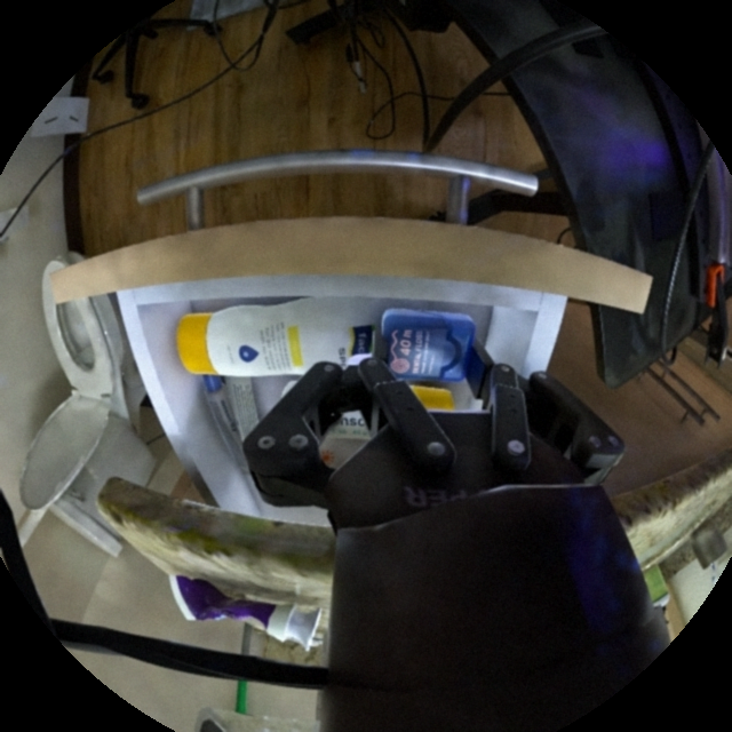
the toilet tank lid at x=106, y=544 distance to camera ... 40.3 centimetres.
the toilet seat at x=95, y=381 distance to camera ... 58.3 centimetres.
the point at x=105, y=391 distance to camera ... 59.3 centimetres.
